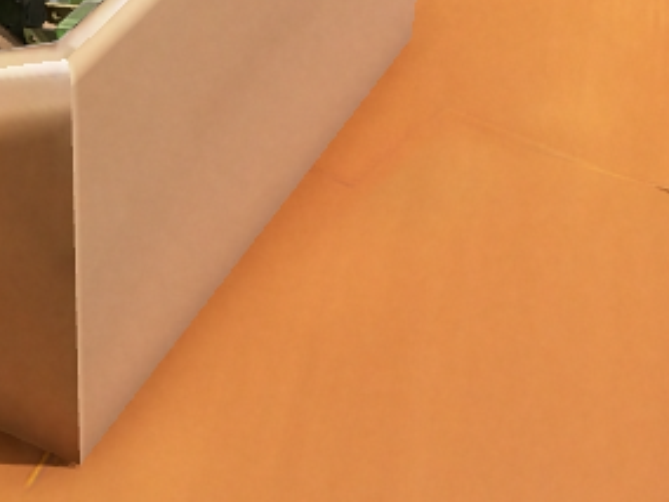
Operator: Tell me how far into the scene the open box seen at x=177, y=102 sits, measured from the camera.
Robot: 417 millimeters
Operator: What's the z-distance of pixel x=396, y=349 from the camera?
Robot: 476 millimeters
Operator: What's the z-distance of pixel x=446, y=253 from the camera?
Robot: 506 millimeters
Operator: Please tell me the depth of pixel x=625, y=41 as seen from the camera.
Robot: 590 millimeters
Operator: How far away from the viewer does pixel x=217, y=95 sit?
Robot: 438 millimeters
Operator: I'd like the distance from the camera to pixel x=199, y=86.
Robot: 425 millimeters
